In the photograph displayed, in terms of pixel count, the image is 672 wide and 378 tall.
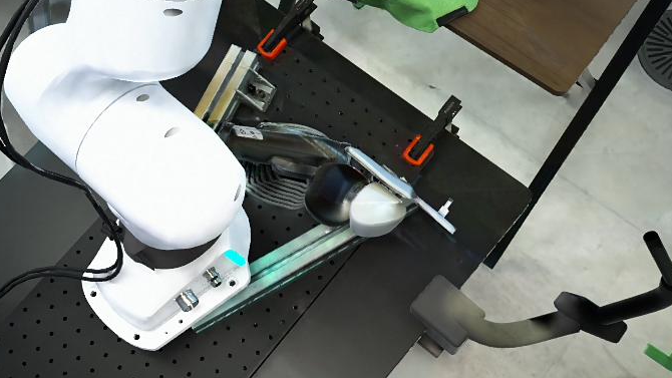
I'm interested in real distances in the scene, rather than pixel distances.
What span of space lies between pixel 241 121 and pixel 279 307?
27.1 centimetres

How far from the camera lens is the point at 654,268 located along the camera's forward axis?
1.807 m

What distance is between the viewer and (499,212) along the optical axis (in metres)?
1.120

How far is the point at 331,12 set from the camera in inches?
81.23

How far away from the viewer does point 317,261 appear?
1.062m

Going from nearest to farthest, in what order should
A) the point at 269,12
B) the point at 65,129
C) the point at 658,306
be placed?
the point at 65,129, the point at 658,306, the point at 269,12

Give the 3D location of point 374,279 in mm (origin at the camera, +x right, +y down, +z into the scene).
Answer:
(51, 119, 1098)

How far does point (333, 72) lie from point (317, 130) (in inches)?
4.05

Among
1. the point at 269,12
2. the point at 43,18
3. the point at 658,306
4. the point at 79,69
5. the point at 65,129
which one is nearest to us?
the point at 79,69

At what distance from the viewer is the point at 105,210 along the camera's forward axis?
44.69 inches

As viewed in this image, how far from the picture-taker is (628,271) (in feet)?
5.933

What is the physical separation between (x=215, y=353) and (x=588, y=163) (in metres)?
1.135

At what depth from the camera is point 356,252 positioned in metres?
1.111

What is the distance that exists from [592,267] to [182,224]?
132.4 centimetres

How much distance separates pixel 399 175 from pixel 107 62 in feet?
1.878

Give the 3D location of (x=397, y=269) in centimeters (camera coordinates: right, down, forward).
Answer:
(8.1, 10.6, 110.1)

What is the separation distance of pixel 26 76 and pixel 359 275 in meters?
0.528

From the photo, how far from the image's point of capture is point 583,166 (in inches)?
74.48

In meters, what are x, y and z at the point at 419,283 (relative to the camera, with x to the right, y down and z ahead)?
(0.110, 0.124, 1.093)

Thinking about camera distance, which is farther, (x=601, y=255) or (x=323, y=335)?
(x=601, y=255)

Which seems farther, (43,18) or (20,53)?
(43,18)

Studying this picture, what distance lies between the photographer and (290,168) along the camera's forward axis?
3.612 feet

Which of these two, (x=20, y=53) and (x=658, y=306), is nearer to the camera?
(x=20, y=53)
